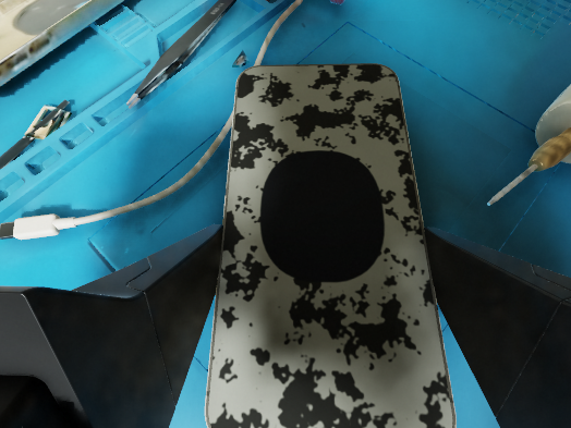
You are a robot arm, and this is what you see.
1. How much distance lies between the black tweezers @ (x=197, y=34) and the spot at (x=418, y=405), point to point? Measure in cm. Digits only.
19.5
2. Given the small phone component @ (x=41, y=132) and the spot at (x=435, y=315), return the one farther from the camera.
small phone component @ (x=41, y=132)
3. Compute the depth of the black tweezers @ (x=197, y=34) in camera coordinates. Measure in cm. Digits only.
16.7
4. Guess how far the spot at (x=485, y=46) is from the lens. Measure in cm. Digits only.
17.4
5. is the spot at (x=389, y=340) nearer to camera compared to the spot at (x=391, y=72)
yes
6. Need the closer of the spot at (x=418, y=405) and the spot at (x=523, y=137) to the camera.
spot at (x=418, y=405)
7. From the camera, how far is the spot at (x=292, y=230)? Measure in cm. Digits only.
10.4
